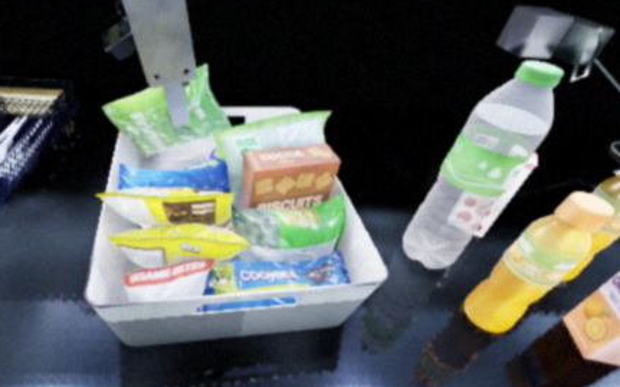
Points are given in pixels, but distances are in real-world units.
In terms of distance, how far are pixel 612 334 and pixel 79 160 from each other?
678 mm

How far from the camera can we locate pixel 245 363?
31.4cm

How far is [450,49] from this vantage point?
795 mm

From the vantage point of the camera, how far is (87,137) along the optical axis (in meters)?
0.55

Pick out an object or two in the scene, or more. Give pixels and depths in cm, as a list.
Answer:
- large clear water bottle [468,200]: 39.5 cm
- yellow snack bag [181,246]: 29.1 cm
- green snack bag [278,242]: 33.5 cm
- white basket [173,321]: 28.0 cm

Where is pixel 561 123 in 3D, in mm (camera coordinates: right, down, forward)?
(548, -153, 933)

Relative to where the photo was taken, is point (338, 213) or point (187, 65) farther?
point (338, 213)

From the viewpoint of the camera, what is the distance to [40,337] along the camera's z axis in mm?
282

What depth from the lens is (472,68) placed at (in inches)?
32.66

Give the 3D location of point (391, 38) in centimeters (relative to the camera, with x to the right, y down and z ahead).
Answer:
(14.5, -30.2, 75.5)

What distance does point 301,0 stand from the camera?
0.68m

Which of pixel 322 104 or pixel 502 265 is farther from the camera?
pixel 322 104

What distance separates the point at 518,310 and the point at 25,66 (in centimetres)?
90.1

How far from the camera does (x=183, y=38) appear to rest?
27.3cm

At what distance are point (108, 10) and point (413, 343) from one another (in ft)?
2.38

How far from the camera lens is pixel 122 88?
2.300 ft

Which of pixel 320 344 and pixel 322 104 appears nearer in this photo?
pixel 320 344

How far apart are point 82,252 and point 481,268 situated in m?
0.49
